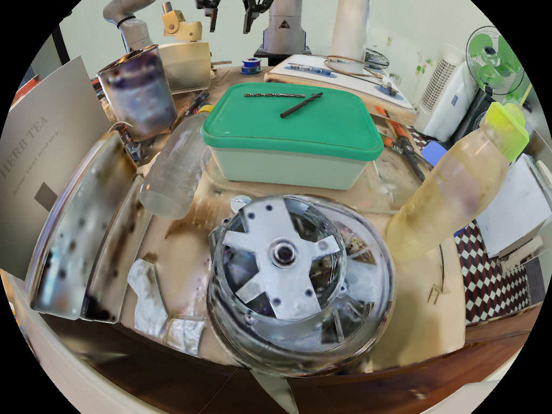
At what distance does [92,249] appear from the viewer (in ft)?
0.33

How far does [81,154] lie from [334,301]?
23.4 cm

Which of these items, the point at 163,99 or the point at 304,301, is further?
the point at 163,99

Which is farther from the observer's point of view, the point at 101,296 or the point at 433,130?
the point at 433,130

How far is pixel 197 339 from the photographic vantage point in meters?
0.12

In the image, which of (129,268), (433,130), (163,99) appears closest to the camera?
(129,268)

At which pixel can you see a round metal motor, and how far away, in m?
[290, 254], 0.109 m

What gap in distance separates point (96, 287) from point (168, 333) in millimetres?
70

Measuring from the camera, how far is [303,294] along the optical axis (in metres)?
0.10

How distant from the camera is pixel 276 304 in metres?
0.10

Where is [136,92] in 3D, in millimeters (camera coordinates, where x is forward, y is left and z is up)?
(178, 182, 148)

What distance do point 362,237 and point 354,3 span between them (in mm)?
424

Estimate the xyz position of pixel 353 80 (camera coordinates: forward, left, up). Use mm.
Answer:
(286, -141, 230)

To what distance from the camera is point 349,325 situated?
0.12 metres

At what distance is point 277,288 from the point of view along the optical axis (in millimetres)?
99

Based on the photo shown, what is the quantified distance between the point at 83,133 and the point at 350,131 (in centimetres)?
23.5

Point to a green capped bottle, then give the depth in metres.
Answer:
[427,216], 0.111 metres

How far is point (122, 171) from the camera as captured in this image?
132 mm

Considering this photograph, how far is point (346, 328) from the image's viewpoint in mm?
120
